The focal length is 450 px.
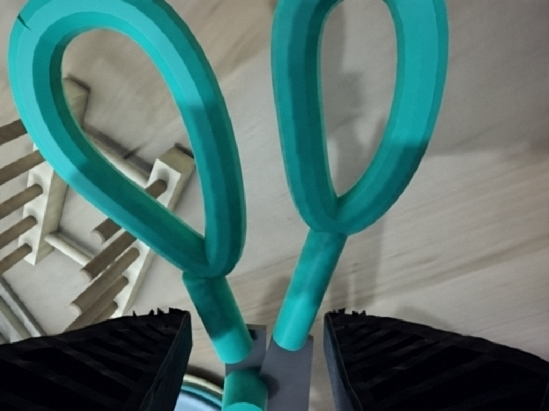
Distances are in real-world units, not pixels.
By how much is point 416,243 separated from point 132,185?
15.1 cm

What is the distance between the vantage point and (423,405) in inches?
3.03

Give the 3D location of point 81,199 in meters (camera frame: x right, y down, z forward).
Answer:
(-0.117, -0.003, 0.274)

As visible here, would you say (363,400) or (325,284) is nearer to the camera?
(363,400)

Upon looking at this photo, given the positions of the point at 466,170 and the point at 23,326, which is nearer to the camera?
the point at 466,170

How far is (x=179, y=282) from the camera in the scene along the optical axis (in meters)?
0.280

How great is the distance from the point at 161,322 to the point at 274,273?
0.142 meters

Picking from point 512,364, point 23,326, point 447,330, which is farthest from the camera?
point 23,326

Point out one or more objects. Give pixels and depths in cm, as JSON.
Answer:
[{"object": "teal scissors", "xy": [298, 111], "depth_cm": 8.7}, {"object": "wooden dish rack", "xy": [39, 208], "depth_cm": 26.5}]

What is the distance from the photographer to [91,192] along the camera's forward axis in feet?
0.314

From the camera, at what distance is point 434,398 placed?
7.7 centimetres

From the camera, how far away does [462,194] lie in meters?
0.193

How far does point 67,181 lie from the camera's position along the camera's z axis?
0.315 ft

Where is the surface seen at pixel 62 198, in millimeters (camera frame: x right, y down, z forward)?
(-130, -4, 275)

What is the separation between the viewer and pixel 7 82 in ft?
0.817

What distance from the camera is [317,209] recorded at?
0.097m

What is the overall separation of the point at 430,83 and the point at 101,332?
8.6 cm

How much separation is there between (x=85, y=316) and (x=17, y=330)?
15.7 cm
